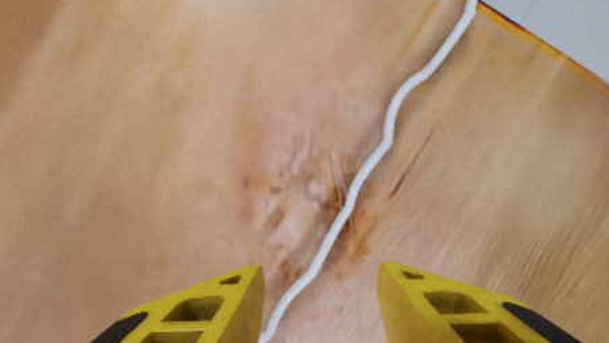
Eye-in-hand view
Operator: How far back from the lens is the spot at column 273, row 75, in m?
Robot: Its depth is about 0.190 m.
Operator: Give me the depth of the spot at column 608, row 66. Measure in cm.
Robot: 87.3 cm, roughly.
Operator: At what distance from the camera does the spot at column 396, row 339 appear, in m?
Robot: It's about 0.075 m away.
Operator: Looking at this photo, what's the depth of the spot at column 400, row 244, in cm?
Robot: The spot at column 400, row 244 sits about 19.6 cm away.
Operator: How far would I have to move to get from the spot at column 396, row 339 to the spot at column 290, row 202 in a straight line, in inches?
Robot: Somewhere around 5.1 in.
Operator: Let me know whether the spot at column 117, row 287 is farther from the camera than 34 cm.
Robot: no
